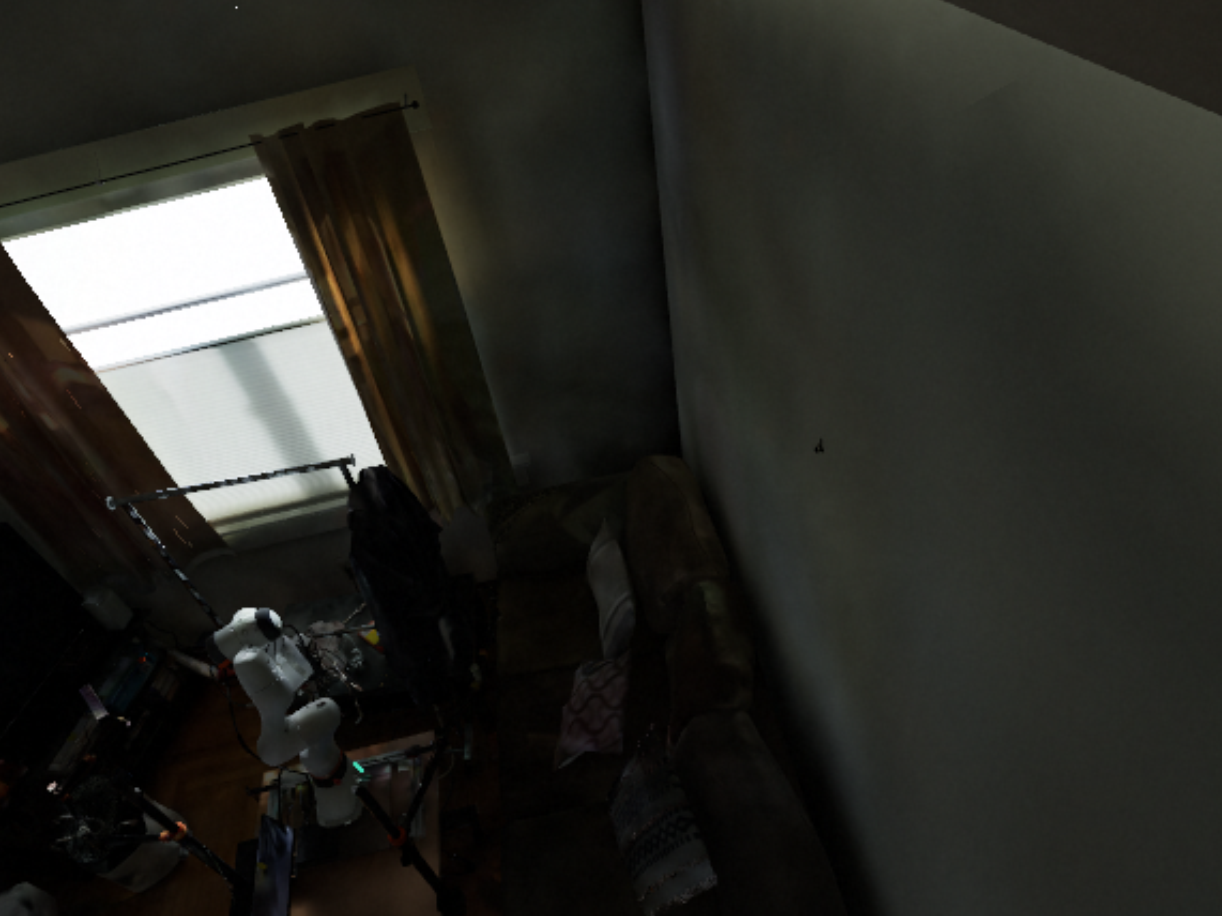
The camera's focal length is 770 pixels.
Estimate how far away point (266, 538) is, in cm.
365.4
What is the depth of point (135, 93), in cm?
236.9
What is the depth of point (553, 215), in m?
2.852
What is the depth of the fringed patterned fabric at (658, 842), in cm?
231.0
